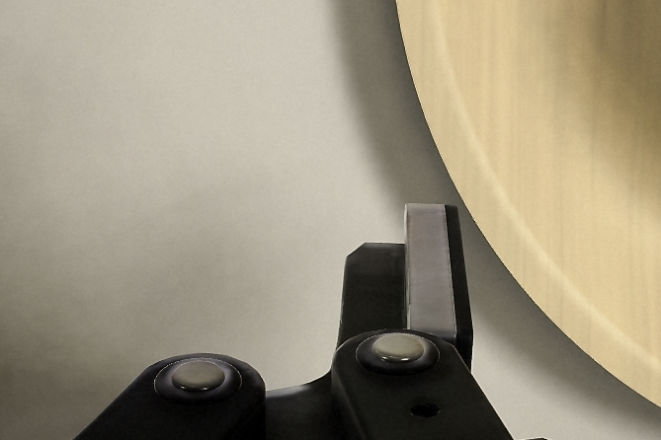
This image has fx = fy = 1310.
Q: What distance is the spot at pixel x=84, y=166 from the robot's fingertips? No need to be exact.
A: about 16 cm
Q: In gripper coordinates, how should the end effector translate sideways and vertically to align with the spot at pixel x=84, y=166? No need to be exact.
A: left by 10 cm, down by 4 cm
